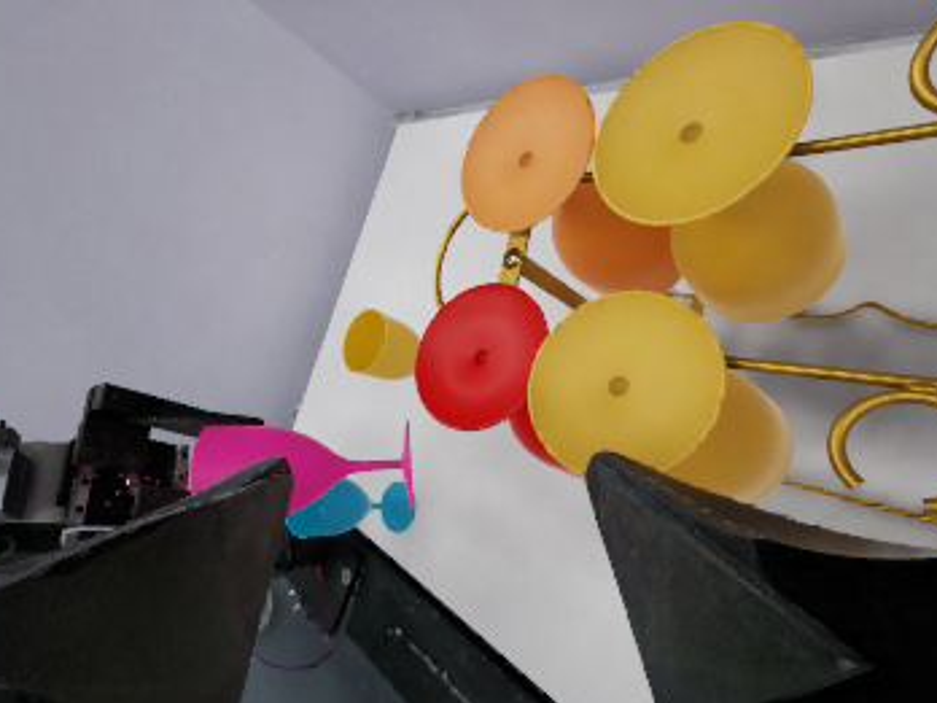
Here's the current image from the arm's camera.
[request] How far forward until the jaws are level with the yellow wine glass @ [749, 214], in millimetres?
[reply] approximately 126 mm
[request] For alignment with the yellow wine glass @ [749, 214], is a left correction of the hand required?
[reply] no
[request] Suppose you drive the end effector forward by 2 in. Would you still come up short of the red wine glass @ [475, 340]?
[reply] yes
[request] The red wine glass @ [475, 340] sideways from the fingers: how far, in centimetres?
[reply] 2.1 cm right
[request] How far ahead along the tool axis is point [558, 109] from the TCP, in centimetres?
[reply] approximately 16.7 cm
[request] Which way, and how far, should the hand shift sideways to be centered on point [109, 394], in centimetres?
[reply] 24.5 cm left
